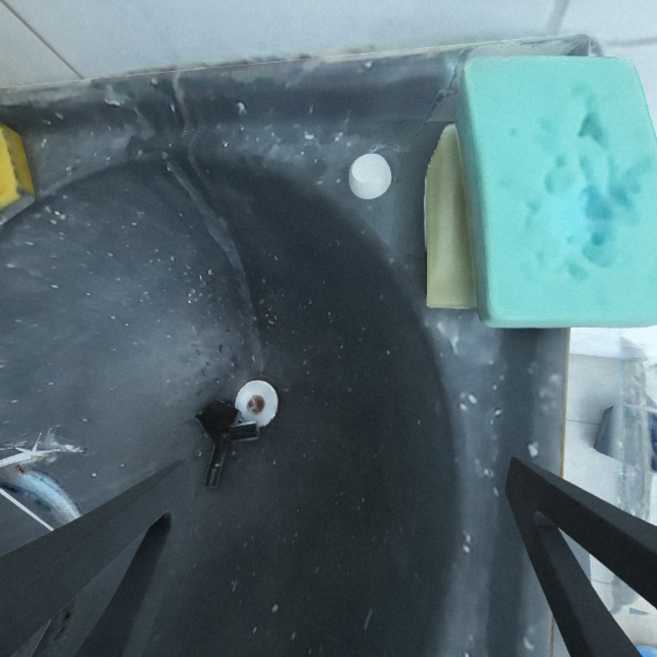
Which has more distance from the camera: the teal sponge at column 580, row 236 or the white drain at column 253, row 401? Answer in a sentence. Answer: Between the white drain at column 253, row 401 and the teal sponge at column 580, row 236, the object deeper in the scene is the white drain.
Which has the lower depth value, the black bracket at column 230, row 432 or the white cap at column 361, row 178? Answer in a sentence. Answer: When the black bracket at column 230, row 432 and the white cap at column 361, row 178 are compared by distance to the camera, the closer is the white cap.
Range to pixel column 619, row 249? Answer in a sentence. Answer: The range from the camera to pixel column 619, row 249 is 129 mm.
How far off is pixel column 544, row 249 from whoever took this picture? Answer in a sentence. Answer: The distance between the camera and pixel column 544, row 249 comes out to 130 mm.
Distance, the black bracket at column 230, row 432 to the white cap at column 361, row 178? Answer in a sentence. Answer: A string stretched from the black bracket at column 230, row 432 to the white cap at column 361, row 178 would measure 325 mm.
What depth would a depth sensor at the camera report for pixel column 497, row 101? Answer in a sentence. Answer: The depth of pixel column 497, row 101 is 137 mm.
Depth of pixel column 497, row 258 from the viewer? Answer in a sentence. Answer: Pixel column 497, row 258 sits 130 mm from the camera.
